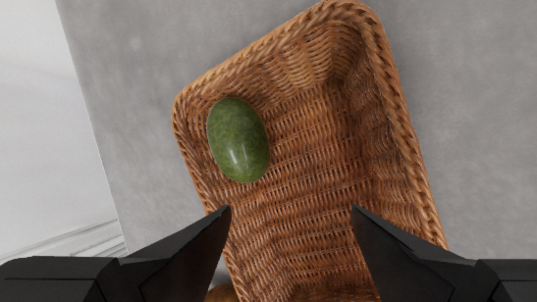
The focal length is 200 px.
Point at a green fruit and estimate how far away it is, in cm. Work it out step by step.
Pixel: (240, 162)
Edges: (224, 98), (252, 182)
Size in the image = sqrt((252 - 224)**2 + (182 - 98)**2) = 89 px
Actual size ~ 8.2 cm
Depth = focal length * actual size / size in the image = 200 * 8.2 / 89 = 18.4 cm
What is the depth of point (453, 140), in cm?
18.9
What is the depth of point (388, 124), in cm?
15.6
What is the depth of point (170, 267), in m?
0.07
